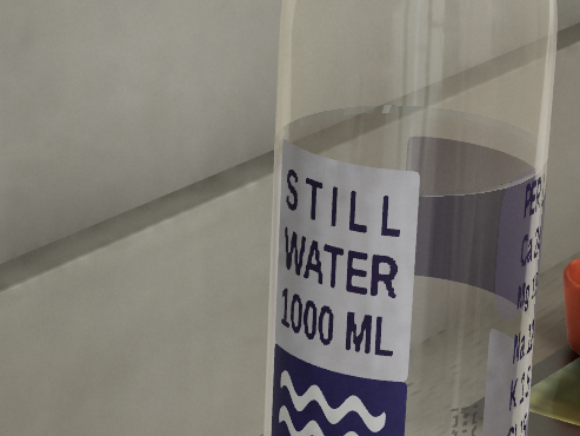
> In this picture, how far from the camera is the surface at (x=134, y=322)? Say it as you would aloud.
Eighty-two centimetres.
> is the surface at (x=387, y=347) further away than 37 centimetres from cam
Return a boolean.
True
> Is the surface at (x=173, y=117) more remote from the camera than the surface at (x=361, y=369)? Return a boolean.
True
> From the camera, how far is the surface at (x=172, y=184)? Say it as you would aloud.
Eighty-five centimetres.
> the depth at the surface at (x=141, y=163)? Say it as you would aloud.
Eighty-three centimetres.
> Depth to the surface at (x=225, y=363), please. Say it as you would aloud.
Eighty-eight centimetres.
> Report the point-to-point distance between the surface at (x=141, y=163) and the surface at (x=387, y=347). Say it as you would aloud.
Twenty-one centimetres.
